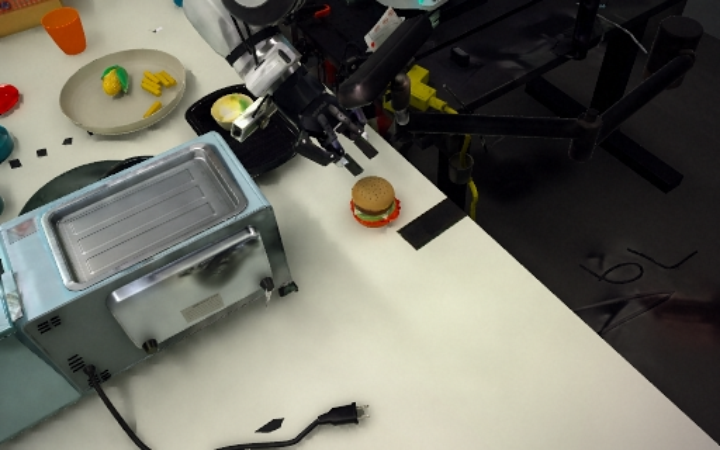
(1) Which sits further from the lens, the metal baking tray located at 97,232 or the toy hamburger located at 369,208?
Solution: Looks like the toy hamburger.
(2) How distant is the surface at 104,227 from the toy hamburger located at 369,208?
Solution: About 38.8 centimeters apart.
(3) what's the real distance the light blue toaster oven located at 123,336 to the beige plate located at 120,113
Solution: Just about 59.5 centimeters.
